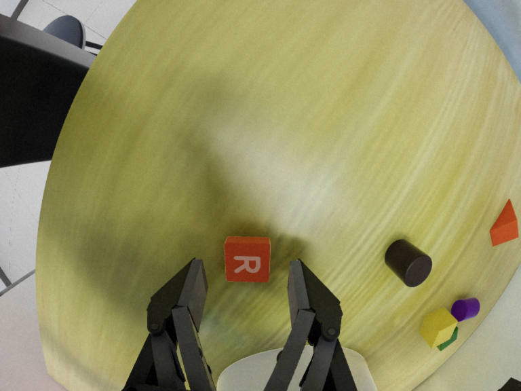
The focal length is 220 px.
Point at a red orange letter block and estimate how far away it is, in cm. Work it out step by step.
Pixel: (243, 268)
Endpoints: (224, 259), (269, 259)
Span in pixels = 269 - 224 = 45 px
Actual span ≈ 3.1 cm
Distance from the camera = focal length × actual span / span in pixels = 220 × 3.1 / 45 = 15.2 cm
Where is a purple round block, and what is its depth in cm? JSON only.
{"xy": [469, 305], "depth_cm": 15.5}
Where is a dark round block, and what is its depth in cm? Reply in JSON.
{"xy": [412, 263], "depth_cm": 12.7}
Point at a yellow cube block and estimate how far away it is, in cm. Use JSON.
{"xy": [444, 328], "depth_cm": 15.0}
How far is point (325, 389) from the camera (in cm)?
6.6
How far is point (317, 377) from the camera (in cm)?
6.8
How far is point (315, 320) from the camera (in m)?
0.093
